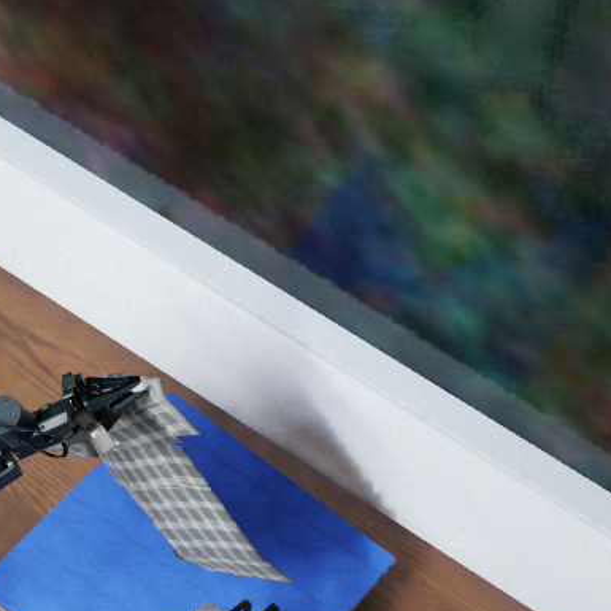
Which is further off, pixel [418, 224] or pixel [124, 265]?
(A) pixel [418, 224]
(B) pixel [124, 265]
B
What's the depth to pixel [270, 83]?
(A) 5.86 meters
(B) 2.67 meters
B
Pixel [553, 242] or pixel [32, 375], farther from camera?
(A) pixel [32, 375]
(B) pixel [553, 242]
A
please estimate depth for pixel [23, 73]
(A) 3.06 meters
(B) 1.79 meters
A
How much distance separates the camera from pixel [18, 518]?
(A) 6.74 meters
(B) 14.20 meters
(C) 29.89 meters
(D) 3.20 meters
D
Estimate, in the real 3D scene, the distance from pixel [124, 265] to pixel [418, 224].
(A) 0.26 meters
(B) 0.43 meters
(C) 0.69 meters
C
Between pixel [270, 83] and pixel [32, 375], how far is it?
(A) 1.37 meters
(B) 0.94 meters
B
